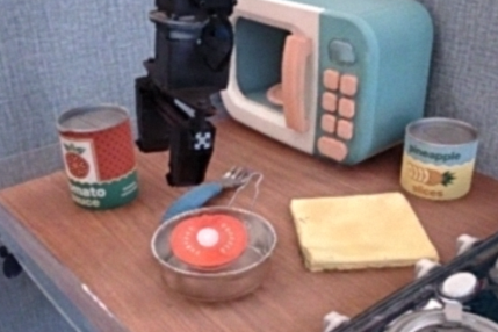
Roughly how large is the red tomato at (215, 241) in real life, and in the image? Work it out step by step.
Physical size ≈ 5.9 cm
Endpoints: (170, 246), (246, 239)
Size in the image = sqrt((246 - 170)^2 + (246 - 239)^2) = 76 px
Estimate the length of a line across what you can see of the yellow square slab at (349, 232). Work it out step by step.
Physical size ≈ 10.7 cm
Endpoints: (298, 236), (422, 227)
Size in the image = sqrt((422 - 298)^2 + (236 - 227)^2) = 124 px
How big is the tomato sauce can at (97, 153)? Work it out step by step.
Physical size ≈ 10.3 cm
Endpoints: (90, 104), (105, 209)
Size in the image = sqrt((105 - 90)^2 + (209 - 104)^2) = 106 px
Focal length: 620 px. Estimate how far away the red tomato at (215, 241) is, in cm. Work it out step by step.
Depth = focal length * physical size / size in the image = 620 * 5.9 / 76 = 48.1 cm
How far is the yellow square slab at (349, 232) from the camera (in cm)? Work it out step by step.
Depth = focal length * physical size / size in the image = 620 * 10.7 / 124 = 53.5 cm
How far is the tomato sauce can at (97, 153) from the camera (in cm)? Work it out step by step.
Depth = focal length * physical size / size in the image = 620 * 10.3 / 106 = 60.2 cm
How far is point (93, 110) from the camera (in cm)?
59.1
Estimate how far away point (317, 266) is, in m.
0.49
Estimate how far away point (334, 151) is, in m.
0.63
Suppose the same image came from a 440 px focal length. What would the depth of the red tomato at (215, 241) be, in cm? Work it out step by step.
Depth = focal length * physical size / size in the image = 440 * 5.9 / 76 = 34.2 cm
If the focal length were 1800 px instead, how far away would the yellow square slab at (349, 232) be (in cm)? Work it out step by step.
Depth = focal length * physical size / size in the image = 1800 * 10.7 / 124 = 155.3 cm
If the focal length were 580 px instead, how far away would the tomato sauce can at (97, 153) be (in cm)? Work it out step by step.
Depth = focal length * physical size / size in the image = 580 * 10.3 / 106 = 56.4 cm
